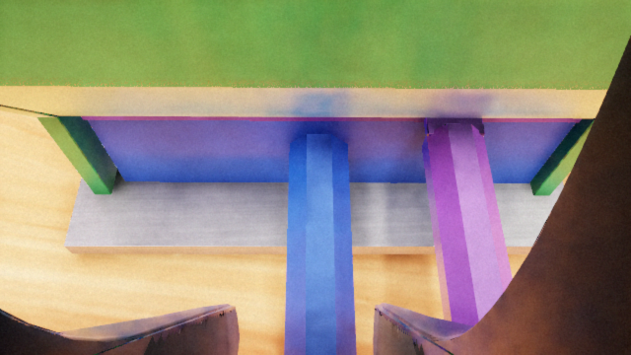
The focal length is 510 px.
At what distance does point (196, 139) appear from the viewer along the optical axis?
0.156 meters

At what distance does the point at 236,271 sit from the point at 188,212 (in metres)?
0.026

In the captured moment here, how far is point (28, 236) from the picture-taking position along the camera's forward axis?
178mm

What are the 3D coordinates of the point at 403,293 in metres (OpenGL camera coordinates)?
(0.029, -0.038, -0.170)

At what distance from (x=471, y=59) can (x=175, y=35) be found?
0.046 metres

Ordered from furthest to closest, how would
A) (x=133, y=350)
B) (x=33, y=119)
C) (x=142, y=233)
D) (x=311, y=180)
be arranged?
(x=33, y=119) → (x=142, y=233) → (x=311, y=180) → (x=133, y=350)

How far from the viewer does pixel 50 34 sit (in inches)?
2.99

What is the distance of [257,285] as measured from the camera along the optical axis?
171mm

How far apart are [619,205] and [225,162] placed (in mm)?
152

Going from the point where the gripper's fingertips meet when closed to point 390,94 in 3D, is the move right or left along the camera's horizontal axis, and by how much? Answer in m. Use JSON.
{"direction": "right", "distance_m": 0.019}

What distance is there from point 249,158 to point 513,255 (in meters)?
0.096

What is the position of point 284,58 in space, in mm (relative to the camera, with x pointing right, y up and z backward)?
(-5, 19, -81)

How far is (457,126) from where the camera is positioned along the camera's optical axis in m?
0.139

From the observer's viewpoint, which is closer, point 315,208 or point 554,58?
point 554,58

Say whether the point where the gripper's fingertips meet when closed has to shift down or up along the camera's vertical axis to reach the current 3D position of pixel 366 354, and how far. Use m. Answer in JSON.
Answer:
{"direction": "down", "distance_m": 0.027}

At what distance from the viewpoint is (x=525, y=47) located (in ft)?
0.259

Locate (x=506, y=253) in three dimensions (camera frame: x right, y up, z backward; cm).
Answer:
(4.7, -1.9, -12.5)

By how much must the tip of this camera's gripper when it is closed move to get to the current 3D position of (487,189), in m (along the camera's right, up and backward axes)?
(0.050, 0.025, -0.010)

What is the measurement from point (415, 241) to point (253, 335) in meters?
0.061

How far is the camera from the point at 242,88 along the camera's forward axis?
87 millimetres

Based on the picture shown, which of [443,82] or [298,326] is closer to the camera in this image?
[443,82]

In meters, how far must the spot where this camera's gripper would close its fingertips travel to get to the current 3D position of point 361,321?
0.052

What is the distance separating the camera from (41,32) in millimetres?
76

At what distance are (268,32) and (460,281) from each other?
0.075 metres

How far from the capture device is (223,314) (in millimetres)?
105

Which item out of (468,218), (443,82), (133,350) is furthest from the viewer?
(468,218)

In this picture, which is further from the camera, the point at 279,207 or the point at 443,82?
the point at 279,207
